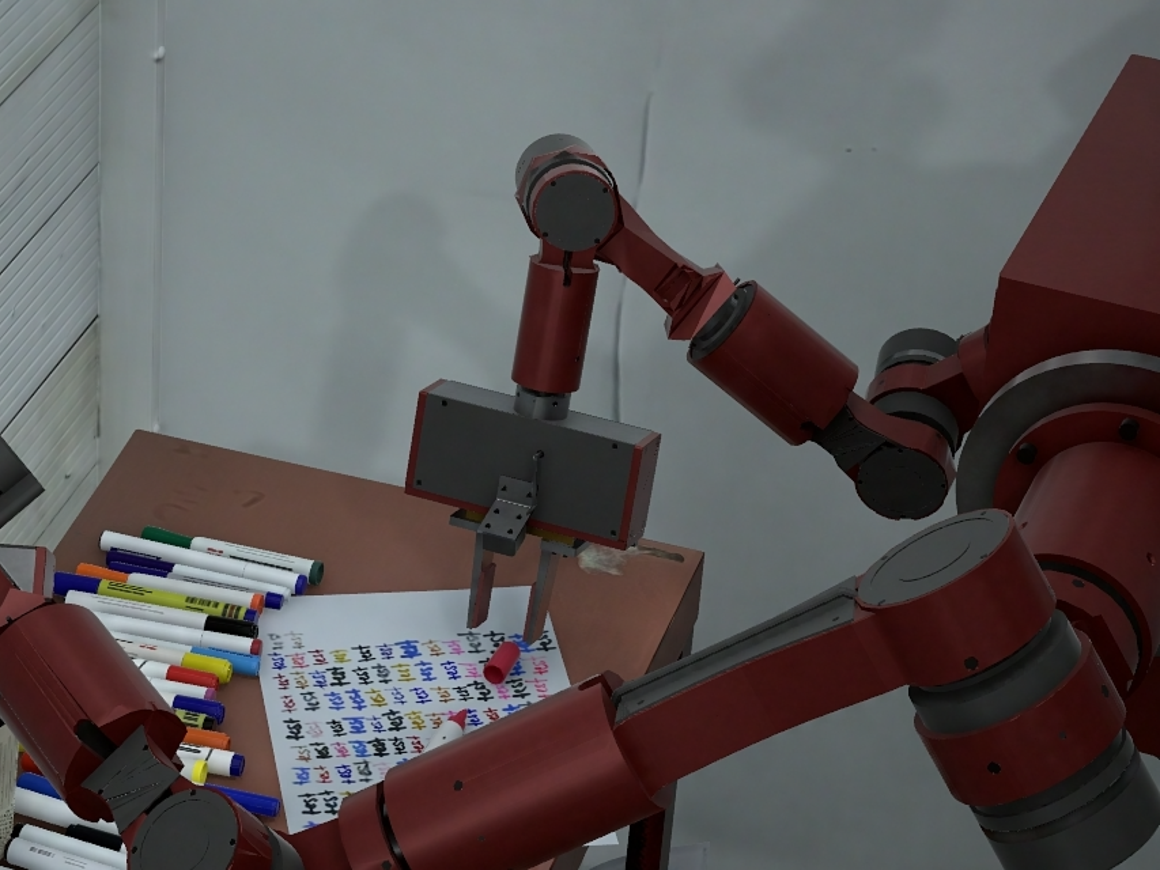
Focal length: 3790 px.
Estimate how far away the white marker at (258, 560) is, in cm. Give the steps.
Actual size ≈ 9.7 cm
Endpoints: (190, 547), (323, 574)
Apparent size = √((323 - 190)² + (574 - 547)²) = 136 px
Depth = focal length · actual size / apparent size = 3790 · 9.7 / 136 = 270.3 cm
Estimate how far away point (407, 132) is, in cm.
316.7
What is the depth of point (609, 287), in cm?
318.2
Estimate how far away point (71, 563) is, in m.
2.69
